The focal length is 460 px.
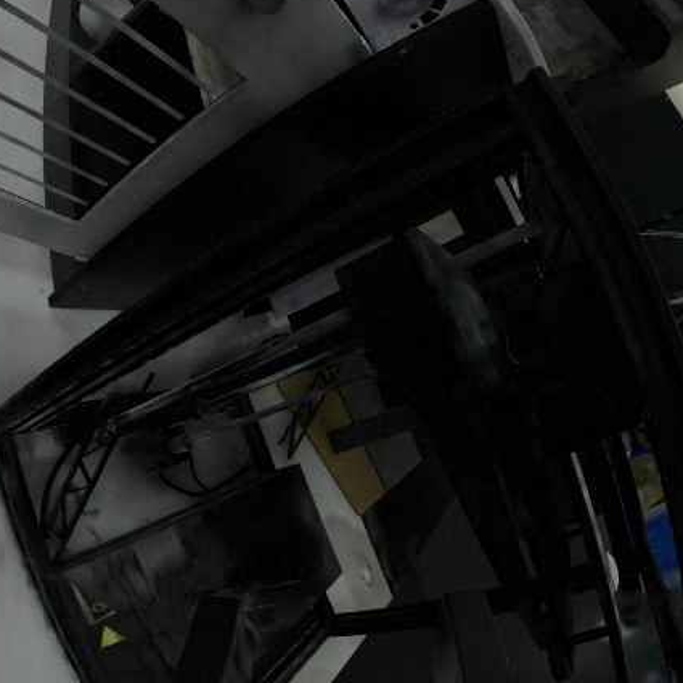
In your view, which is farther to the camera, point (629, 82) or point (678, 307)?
point (678, 307)

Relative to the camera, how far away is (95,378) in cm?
26.1

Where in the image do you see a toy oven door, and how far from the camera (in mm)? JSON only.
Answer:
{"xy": [29, 47], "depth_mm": 195}

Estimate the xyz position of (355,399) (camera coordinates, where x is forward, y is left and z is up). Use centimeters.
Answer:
(104.5, -3.3, -13.2)

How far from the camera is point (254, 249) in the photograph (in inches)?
7.66

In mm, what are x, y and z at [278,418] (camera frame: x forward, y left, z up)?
(760, 105, -130)

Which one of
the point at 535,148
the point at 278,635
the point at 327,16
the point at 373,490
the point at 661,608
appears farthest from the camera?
the point at 373,490

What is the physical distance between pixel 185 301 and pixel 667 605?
48.1 centimetres

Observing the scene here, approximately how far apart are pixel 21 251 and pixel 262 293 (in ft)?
1.255

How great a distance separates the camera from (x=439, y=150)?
15.9 cm

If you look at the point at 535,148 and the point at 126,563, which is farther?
the point at 126,563

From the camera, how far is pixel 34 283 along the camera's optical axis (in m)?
0.431

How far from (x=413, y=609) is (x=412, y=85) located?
60.6cm

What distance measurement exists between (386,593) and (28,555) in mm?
708

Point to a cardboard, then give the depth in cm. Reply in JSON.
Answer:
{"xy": [323, 418], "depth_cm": 87.9}

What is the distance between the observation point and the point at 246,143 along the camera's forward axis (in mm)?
321

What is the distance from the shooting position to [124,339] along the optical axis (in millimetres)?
233

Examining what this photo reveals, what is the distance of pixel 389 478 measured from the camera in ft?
3.406

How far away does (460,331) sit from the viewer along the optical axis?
24.8cm
